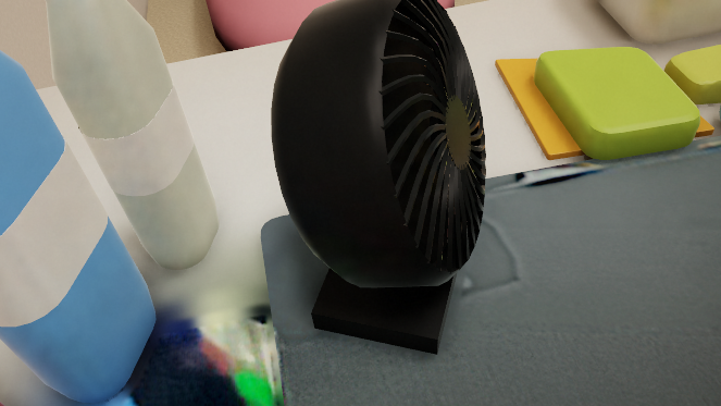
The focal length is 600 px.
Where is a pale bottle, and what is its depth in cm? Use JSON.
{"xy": [143, 120], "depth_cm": 24.5}
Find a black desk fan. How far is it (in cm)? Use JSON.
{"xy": [375, 135], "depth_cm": 18.5}
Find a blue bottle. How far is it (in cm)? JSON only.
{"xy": [17, 261], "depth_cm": 19.8}
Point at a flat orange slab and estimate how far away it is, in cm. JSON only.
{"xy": [548, 140], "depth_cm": 33.3}
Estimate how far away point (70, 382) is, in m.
0.247
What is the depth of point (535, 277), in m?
0.278
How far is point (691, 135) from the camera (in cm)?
31.2
